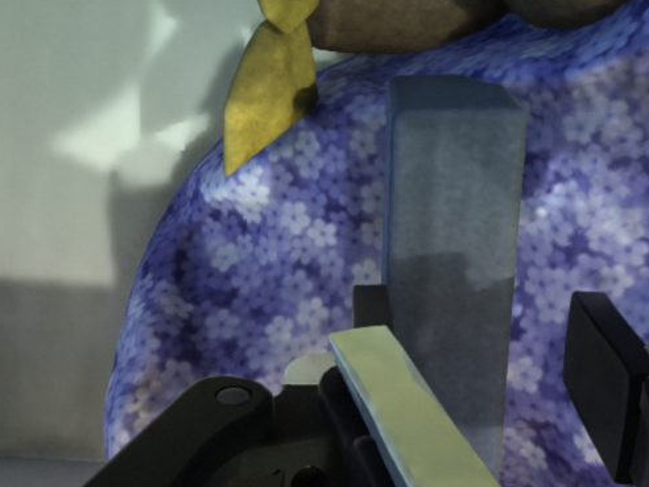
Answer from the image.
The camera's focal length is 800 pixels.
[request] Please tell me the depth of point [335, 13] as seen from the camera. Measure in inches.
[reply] Roughly 8.7 inches.
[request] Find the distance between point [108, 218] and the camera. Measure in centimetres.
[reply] Roughly 29.1 centimetres.
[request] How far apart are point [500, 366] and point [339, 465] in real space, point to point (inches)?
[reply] Roughly 2.9 inches.
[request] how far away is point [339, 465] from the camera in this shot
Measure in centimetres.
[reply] Roughly 12.6 centimetres.
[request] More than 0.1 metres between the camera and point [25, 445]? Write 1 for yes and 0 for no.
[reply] 1
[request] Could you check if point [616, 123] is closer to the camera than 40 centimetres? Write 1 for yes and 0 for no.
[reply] 1
